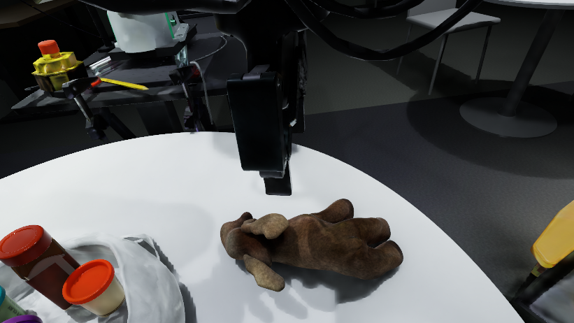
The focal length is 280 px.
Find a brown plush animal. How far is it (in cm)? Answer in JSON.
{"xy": [304, 242], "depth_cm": 31.1}
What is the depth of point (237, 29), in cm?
16.0
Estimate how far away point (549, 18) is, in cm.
143.5
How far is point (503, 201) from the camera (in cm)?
132.0
